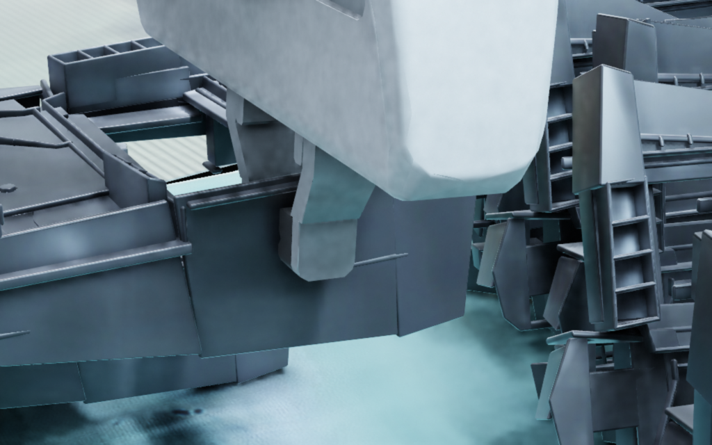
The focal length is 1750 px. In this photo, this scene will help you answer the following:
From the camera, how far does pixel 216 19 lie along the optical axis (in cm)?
50.6

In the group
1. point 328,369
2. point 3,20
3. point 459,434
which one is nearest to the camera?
point 459,434

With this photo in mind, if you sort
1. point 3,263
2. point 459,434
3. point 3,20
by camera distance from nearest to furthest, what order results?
point 3,263 < point 459,434 < point 3,20

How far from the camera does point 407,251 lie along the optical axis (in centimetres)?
52.6

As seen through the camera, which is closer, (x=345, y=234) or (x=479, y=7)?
(x=479, y=7)

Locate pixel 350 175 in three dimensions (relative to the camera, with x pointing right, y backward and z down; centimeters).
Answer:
(-0.2, -47.7, -1.3)

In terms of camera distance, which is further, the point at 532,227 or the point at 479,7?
the point at 532,227

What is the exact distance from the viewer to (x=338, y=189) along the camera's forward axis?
480 mm

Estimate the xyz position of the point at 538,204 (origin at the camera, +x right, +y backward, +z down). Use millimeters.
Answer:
(64, -618, -7)

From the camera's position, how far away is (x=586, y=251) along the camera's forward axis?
0.538 metres

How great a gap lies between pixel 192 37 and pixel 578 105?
122mm

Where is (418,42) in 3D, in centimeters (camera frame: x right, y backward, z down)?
(1.4, -39.7, -4.1)

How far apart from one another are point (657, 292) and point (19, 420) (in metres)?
0.272

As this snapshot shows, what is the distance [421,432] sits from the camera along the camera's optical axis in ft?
2.161

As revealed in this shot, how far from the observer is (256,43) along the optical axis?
479 millimetres

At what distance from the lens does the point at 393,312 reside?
1.739 ft

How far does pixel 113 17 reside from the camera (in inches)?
49.85

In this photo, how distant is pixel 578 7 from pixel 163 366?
0.686 feet

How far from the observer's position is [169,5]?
0.541 meters

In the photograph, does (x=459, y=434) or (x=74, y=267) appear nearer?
(x=74, y=267)

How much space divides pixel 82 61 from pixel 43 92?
24 millimetres

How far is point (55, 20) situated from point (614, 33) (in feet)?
2.496

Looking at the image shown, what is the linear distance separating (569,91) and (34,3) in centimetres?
77.5
